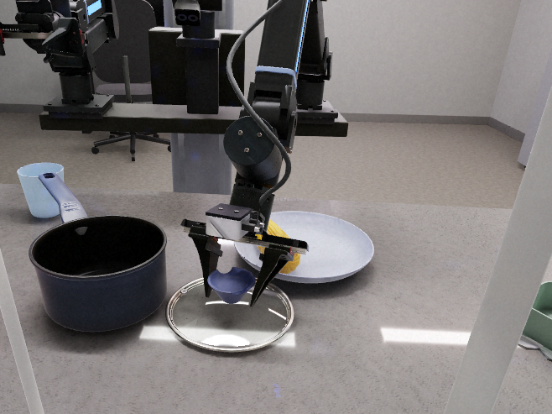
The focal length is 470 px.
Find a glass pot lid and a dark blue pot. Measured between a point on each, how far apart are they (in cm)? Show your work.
Glass pot lid: at (215, 325), depth ~ 58.0 cm
Dark blue pot: at (95, 291), depth ~ 54.9 cm
Gap across the image ~ 14.5 cm
Depth gap = 58.0 - 54.9 = 3.1 cm
Straight-line distance = sqrt(gap across the image**2 + depth gap**2) = sqrt(14.5**2 + 3.1**2) = 14.8 cm
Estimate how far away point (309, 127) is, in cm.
104.1
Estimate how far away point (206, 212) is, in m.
0.53
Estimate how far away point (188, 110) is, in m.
1.05
